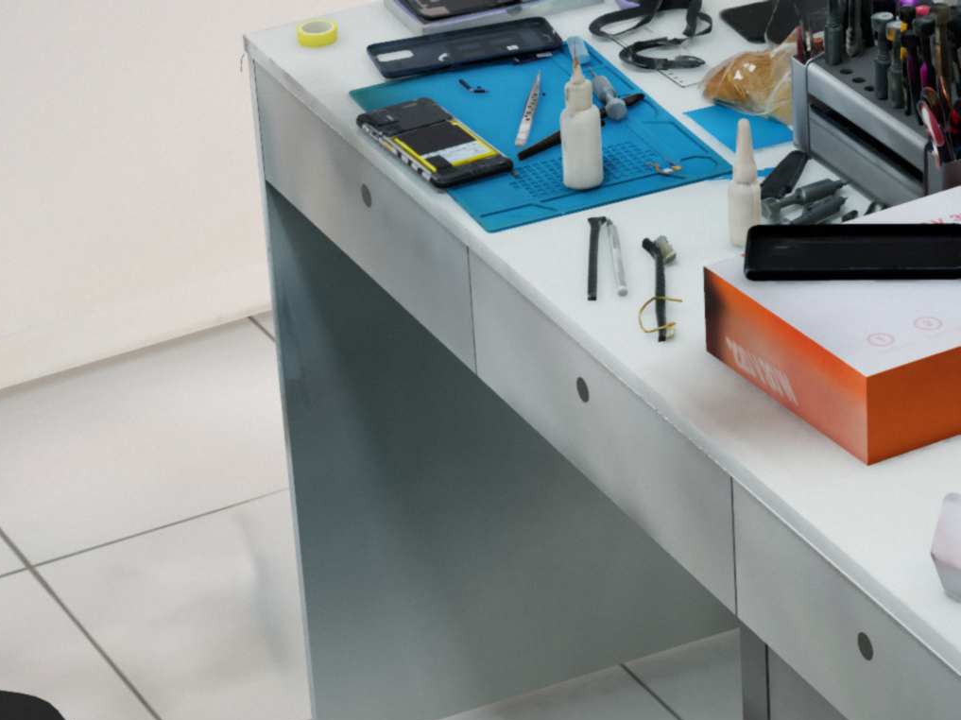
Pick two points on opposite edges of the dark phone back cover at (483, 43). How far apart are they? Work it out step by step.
Physical size ≈ 16.8 cm
Edge pixels: (373, 62), (555, 32)
Size in the image = √((555 - 373)² + (62 - 32)²) = 184 px
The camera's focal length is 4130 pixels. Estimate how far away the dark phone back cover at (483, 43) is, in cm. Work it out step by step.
Distance from the camera = focal length · physical size / size in the image = 4130 · 16.8 / 184 = 377.1 cm
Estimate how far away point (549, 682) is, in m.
4.23
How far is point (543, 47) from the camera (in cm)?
367.4
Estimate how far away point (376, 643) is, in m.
4.12
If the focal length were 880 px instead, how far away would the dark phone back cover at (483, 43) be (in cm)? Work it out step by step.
Distance from the camera = focal length · physical size / size in the image = 880 · 16.8 / 184 = 80.3 cm
